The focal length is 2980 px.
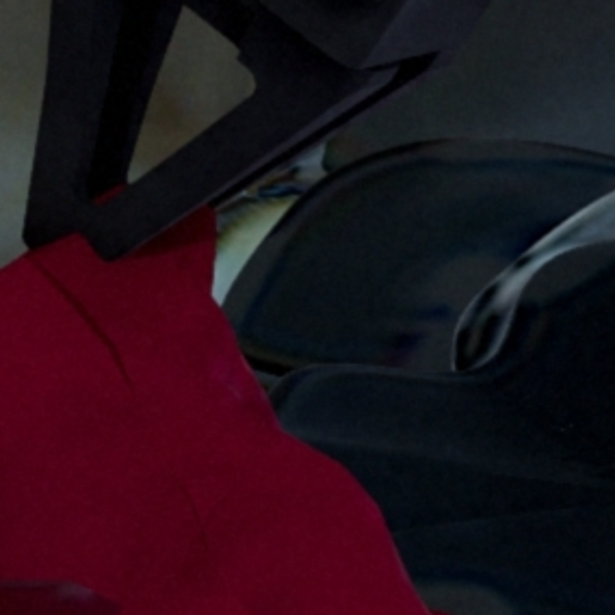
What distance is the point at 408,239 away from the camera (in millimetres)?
1033

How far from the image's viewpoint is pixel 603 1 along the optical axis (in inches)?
47.51

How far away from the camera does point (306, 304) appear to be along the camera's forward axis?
101.0 centimetres

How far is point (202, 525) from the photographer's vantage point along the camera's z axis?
532mm

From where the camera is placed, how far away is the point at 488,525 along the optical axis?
798 millimetres

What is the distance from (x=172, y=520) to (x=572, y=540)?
27.9 centimetres

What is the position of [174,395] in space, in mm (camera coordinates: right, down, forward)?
(-24, 16, 542)

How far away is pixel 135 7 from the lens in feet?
1.85

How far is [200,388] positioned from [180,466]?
18 millimetres

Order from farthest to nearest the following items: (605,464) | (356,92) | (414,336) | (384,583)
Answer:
(414,336) → (605,464) → (384,583) → (356,92)

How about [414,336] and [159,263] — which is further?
[414,336]

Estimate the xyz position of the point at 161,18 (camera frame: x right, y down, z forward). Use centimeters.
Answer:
(-2.8, -5.5, 56.5)

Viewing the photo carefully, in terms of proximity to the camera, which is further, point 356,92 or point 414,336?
point 414,336

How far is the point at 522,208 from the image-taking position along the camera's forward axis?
3.422ft

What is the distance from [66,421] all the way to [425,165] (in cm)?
54.1

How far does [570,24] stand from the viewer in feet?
3.98

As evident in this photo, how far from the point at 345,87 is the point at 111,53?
5.6 cm

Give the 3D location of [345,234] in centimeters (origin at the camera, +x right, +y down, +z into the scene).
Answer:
(1.3, -2.5, 102.8)

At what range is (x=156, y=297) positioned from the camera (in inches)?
21.85

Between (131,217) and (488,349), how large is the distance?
1.124ft

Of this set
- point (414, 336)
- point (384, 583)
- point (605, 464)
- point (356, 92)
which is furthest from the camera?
point (414, 336)

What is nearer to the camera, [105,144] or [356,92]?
[356,92]
